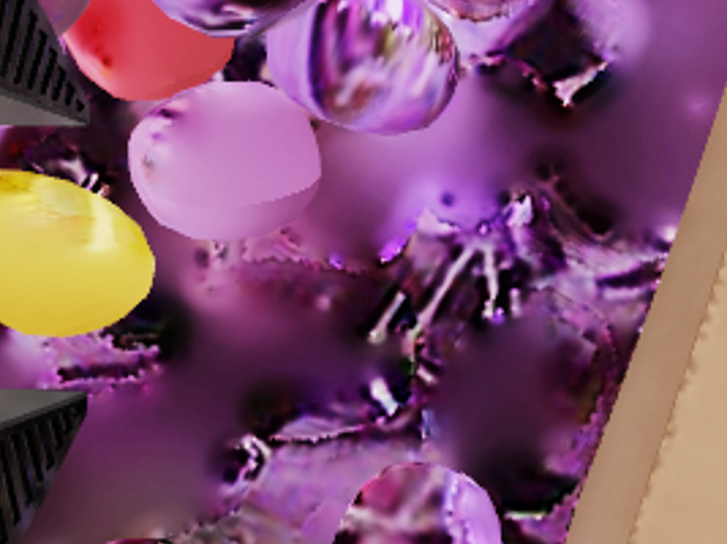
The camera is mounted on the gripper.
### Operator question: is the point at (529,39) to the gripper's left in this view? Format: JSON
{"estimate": false}

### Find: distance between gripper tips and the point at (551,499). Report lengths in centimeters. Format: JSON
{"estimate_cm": 12.2}

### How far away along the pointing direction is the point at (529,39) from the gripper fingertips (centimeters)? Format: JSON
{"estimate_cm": 3.9}

